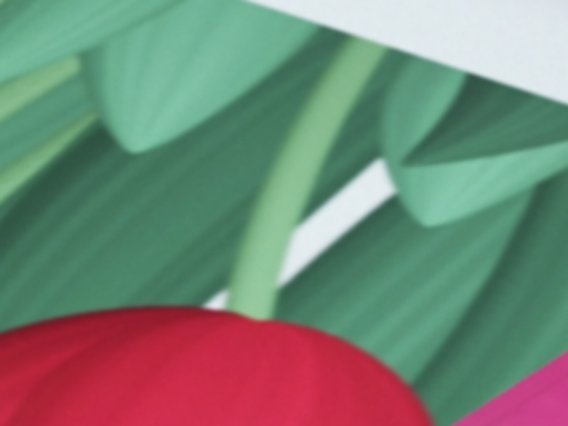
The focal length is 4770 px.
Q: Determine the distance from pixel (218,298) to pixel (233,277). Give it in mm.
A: 5
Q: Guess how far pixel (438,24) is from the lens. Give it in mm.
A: 497
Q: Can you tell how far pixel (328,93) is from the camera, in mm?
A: 481
